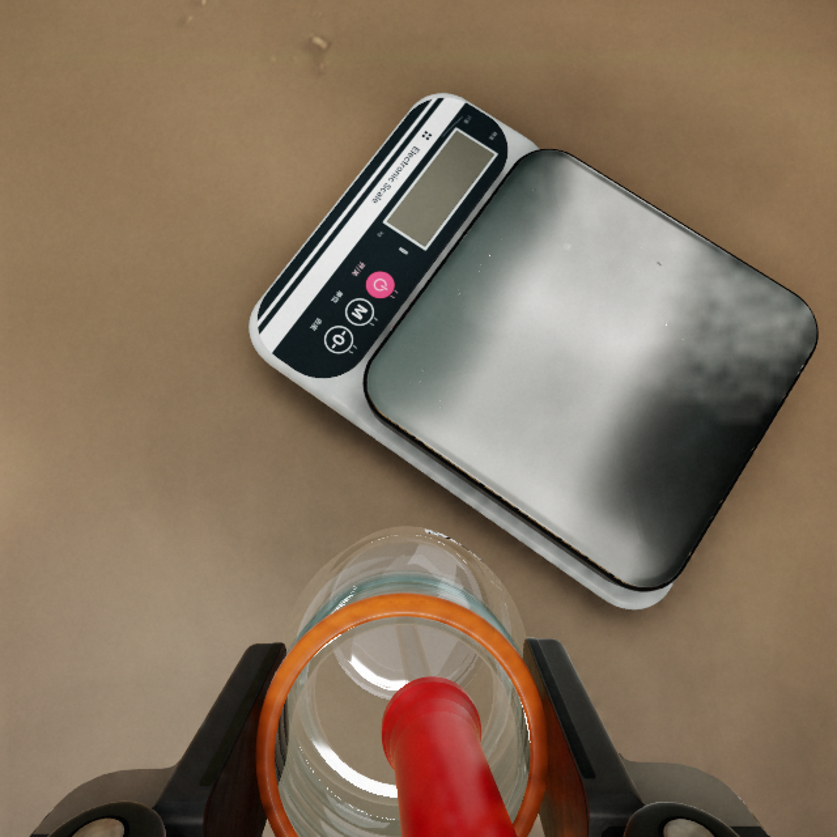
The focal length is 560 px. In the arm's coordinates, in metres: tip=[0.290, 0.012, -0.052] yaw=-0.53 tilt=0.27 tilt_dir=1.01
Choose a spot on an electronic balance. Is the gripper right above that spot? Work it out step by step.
Electronic balance: pixel (661, 365)
Going straight down, the gripper lands at: (407, 646)
Gap right in the picture ≈ 0.097 m
Gap up in the picture ≈ 0.087 m
Picture right, in the arm's axes = (cos(yaw), sin(yaw)) = (cos(-0.53), sin(-0.53)) = (0.863, -0.506)
Picture up, in the arm's axes = (-sin(yaw), cos(yaw)) = (0.506, 0.863)
Move = gap right × picture right + gap up × picture up = 0.097 × (0.863, -0.506) + 0.087 × (0.506, 0.863) = (0.128, 0.026) m
Goal = tip + move = (0.290, 0.012) + (0.128, 0.026) = (0.418, 0.038) m
Length of the move = √(0.128² + 0.026²) = 0.131 m
Lined up (within 0.02 m)? 0.131 ≥ 0.02, so no
